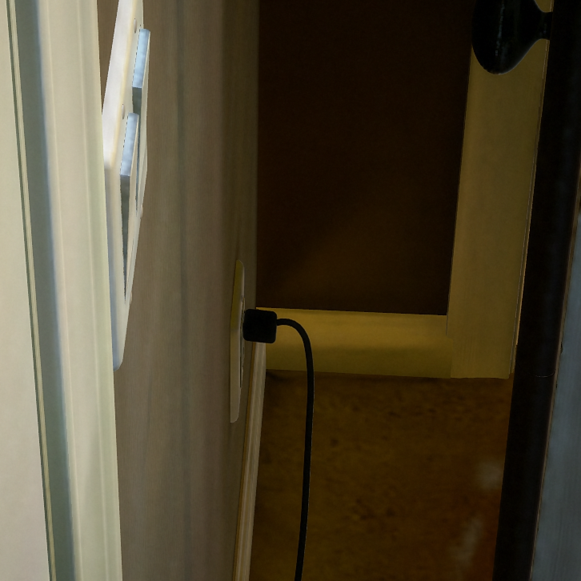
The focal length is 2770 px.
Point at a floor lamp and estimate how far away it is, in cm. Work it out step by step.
Location: (511, 518)
Endpoints: (525, 272), (567, 276)
Size in pixels = sqrt((567 - 525)**2 + (276 - 272)**2) = 42 px
Physical size ~ 2.1 cm
Depth = focal length * physical size / size in pixels = 2770 * 2.1 / 42 = 138.5 cm
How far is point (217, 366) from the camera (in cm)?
185.5
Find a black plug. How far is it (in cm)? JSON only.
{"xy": [265, 320], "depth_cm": 205.2}
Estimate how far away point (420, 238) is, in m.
2.414
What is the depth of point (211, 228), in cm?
170.2
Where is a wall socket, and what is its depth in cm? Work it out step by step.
Location: (234, 370)
Endpoints: (236, 420), (238, 260)
Size in pixels = sqrt((238 - 236)**2 + (420 - 260)**2) = 160 px
Physical size ~ 12.4 cm
Depth = focal length * physical size / size in pixels = 2770 * 12.4 / 160 = 214.7 cm
